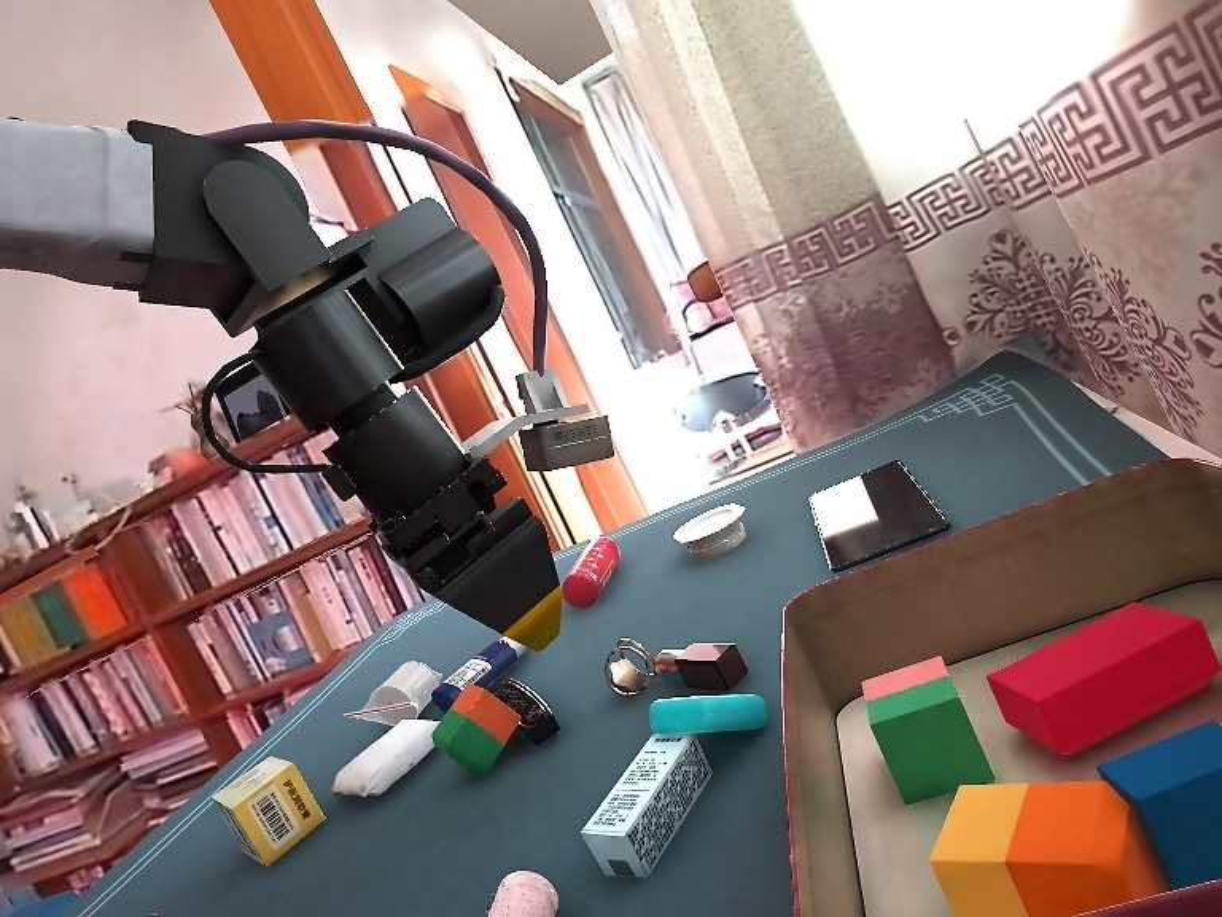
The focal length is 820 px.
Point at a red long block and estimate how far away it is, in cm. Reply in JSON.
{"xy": [1038, 701], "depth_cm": 27.5}
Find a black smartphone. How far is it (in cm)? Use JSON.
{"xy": [848, 529], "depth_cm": 59.7}
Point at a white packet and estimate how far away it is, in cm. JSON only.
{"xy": [395, 745], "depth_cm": 56.2}
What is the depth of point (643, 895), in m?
0.33
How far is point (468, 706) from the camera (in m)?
0.51
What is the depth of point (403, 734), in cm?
57.4
